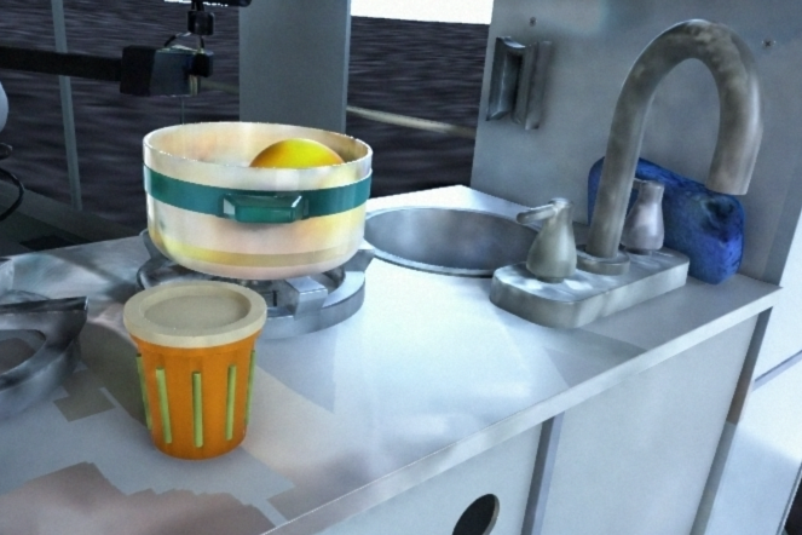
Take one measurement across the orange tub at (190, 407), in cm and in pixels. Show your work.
True size ≈ 4.0 cm
Edges: (142, 397), (251, 392)
Size in pixels = √((251 - 142)² + (397 - 392)²) = 109 px
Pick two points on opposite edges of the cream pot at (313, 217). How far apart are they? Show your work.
True size ≈ 11.3 cm
Edges: (146, 200), (367, 200)
Size in pixels = 367 - 146 = 221 px
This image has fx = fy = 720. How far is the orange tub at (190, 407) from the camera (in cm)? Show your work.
Distance from the camera = focal length × true size / size in pixels = 720 × 4.0 / 109 = 26.4 cm
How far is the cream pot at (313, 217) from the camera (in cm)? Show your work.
Distance from the camera = focal length × true size / size in pixels = 720 × 11.3 / 221 = 36.8 cm
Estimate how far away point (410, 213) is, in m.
0.60
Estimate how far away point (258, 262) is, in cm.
35.2
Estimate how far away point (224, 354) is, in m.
0.25
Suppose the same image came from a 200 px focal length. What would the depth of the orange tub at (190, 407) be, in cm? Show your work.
Distance from the camera = focal length × true size / size in pixels = 200 × 4.0 / 109 = 7.3 cm
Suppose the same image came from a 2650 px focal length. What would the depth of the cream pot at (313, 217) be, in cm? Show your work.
Distance from the camera = focal length × true size / size in pixels = 2650 × 11.3 / 221 = 135.5 cm
